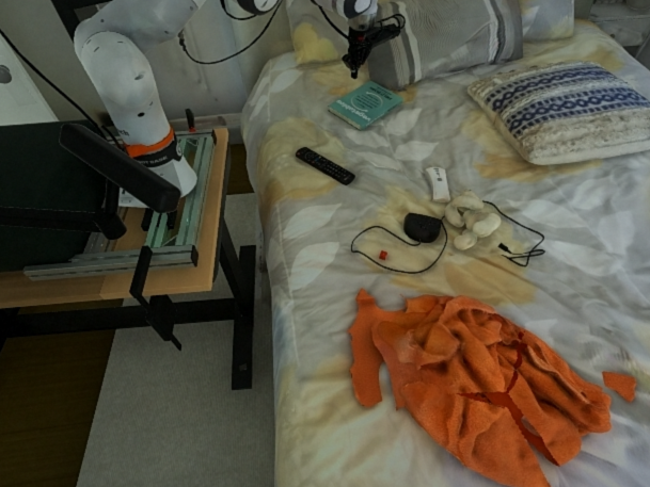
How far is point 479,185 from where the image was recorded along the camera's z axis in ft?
3.708

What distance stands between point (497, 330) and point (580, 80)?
3.362 feet

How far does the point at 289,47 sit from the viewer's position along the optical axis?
1.738 metres

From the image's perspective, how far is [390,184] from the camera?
1109 mm

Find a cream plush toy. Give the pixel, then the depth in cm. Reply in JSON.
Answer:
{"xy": [469, 198], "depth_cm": 97.7}

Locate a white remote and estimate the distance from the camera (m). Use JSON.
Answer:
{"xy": [437, 183], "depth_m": 1.092}

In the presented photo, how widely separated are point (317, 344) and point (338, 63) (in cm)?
122.2

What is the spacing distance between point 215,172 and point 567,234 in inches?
39.08

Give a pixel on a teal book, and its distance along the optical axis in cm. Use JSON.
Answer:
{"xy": [363, 103], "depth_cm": 136.0}

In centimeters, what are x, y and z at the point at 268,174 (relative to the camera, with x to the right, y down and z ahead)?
(-17.8, -21.8, 117.8)

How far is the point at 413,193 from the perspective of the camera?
1094 mm

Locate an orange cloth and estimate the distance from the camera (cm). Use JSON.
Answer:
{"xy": [419, 343], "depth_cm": 66.9}

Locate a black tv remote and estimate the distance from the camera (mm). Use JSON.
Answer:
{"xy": [325, 163], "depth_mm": 1155}

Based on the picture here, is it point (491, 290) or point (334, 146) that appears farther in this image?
point (334, 146)

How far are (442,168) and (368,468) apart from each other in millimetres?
836

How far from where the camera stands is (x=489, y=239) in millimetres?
997

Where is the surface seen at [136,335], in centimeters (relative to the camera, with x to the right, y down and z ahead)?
(-78.0, 37.9, 155.3)

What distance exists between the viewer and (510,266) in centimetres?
93.1

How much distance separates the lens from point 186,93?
6.907ft

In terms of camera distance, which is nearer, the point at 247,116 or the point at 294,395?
the point at 294,395

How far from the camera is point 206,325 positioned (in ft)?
5.181

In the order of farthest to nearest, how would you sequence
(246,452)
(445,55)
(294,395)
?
(445,55) → (246,452) → (294,395)
